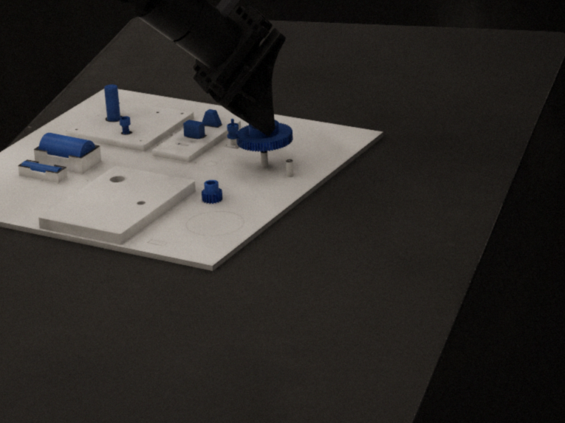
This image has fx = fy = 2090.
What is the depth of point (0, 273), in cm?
214.4
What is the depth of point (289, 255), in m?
2.139
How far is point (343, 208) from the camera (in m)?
2.235
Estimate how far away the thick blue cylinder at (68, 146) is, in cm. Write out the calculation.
True span: about 6.0 cm
Edge pixels: (40, 141), (90, 151)
Apparent span = sqrt((90 - 40)^2 + (151 - 141)^2) = 51 px
Depth = focal length * true span / apparent span = 2090 * 6.0 / 51 = 245.9 cm
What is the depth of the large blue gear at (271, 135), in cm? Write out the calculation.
True span: about 6.3 cm
Edge pixels: (236, 141), (292, 132)
Apparent span = sqrt((292 - 236)^2 + (141 - 132)^2) = 57 px
Depth = focal length * true span / apparent span = 2090 * 6.3 / 57 = 231.0 cm
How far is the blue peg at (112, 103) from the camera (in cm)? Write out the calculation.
True span: about 4.3 cm
Edge pixels: (110, 84), (114, 120)
Apparent span = sqrt((114 - 110)^2 + (120 - 84)^2) = 36 px
Depth = focal length * true span / apparent span = 2090 * 4.3 / 36 = 249.6 cm
